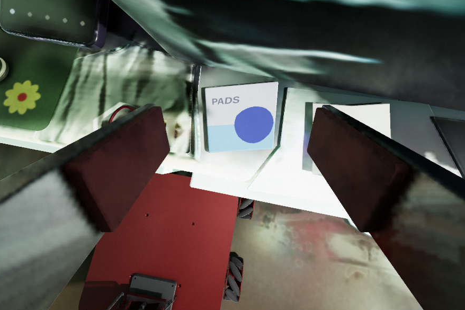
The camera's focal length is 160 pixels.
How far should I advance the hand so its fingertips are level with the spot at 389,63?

27 mm

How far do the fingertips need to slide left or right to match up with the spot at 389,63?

right by 82 mm

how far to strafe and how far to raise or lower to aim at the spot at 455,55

right by 98 mm; up by 31 mm

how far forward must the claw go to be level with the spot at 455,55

12 mm

